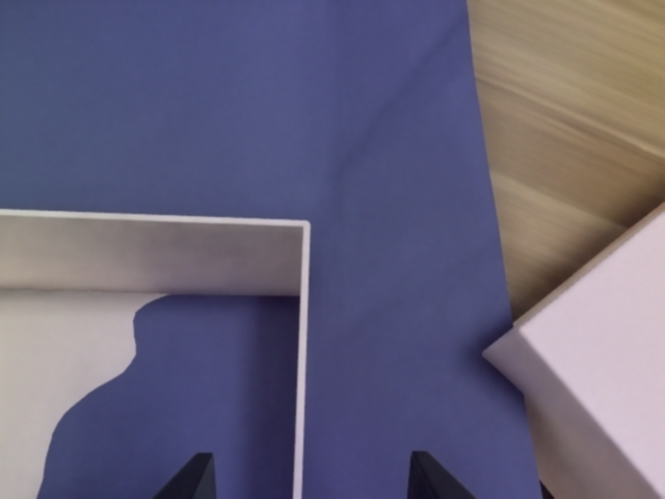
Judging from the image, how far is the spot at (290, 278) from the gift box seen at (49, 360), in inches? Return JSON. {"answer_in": 3.5}
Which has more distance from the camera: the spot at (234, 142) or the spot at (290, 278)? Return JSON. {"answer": "spot at (234, 142)"}
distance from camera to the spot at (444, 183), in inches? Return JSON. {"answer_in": 8.2}
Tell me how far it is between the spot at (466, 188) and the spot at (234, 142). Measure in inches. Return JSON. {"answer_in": 3.7}
